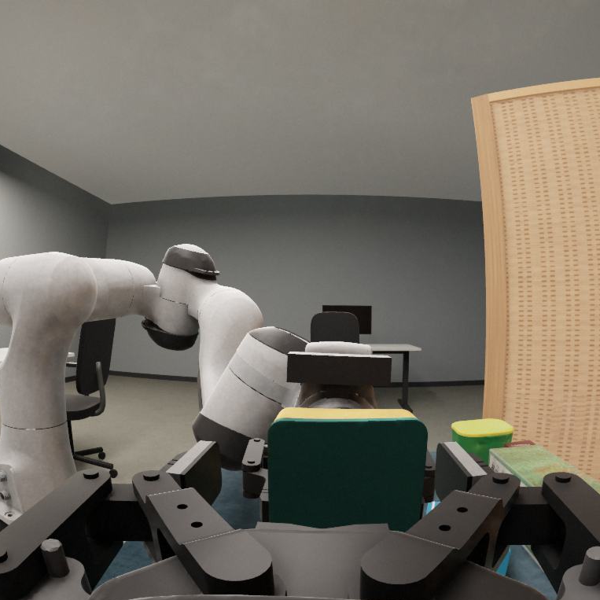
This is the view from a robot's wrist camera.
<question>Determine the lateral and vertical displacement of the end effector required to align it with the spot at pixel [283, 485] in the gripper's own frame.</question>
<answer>22 millimeters left; 22 millimeters down.</answer>
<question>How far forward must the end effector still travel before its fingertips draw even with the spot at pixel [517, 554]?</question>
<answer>253 millimeters.</answer>
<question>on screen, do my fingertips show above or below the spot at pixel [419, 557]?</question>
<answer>Above.</answer>
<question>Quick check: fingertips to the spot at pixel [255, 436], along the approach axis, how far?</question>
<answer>259 millimeters.</answer>
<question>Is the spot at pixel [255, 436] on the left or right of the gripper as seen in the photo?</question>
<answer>Left.</answer>
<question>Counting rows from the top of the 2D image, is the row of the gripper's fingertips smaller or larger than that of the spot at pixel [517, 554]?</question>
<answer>Smaller.</answer>
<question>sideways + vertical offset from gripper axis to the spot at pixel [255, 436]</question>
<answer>86 millimeters left; 75 millimeters down.</answer>
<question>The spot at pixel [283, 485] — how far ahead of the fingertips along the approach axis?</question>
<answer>24 millimeters.</answer>
